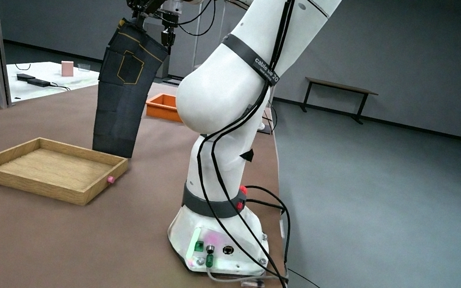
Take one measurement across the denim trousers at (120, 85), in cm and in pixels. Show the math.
Physical span ≈ 14.5 cm
Opposite edges: (98, 78), (147, 95)
Apparent span = √((147 − 98)² + (95 − 78)²) = 52 px
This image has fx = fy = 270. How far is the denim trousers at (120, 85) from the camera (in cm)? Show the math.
Distance from the camera = focal length × physical span ÷ apparent span = 270 × 14.5 ÷ 52 = 75.3 cm
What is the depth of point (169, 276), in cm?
51.8
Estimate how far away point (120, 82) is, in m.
0.77
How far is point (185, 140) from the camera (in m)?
1.19
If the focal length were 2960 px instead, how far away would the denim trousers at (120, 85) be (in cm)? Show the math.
Distance from the camera = focal length × physical span ÷ apparent span = 2960 × 14.5 ÷ 52 = 825.4 cm
